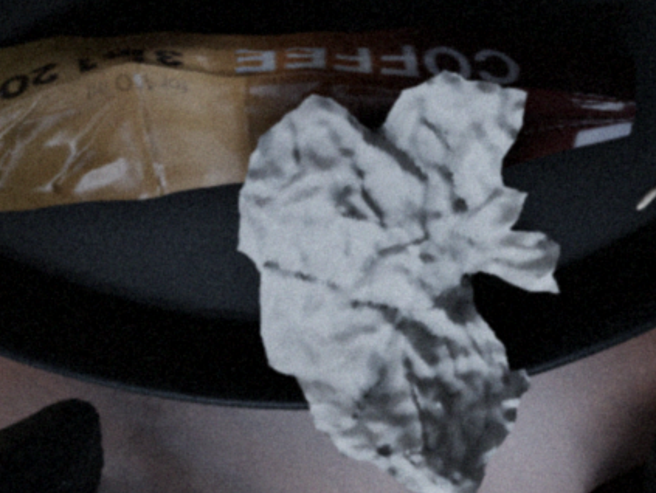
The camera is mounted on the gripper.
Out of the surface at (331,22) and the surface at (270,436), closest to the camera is the surface at (331,22).
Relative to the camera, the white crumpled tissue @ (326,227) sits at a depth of 13.2 cm.
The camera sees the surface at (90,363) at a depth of 17.7 cm.
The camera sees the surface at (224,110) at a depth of 13.9 cm.
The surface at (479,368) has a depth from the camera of 15.2 cm.
